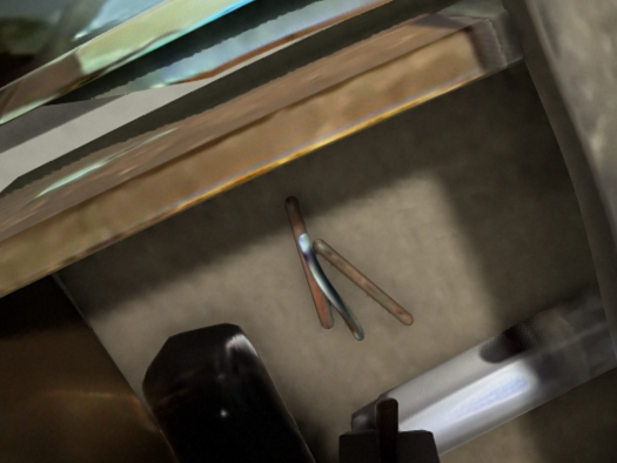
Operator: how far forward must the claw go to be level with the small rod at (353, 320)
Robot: 98 mm
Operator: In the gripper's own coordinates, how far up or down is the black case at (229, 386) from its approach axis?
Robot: Down 38 mm
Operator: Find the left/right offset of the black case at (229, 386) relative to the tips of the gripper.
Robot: Left 45 mm
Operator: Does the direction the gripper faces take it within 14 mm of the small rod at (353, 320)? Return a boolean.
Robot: False
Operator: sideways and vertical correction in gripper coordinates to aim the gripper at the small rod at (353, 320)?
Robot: Left 2 mm, then down 27 mm
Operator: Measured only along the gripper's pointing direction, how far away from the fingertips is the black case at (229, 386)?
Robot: 78 mm
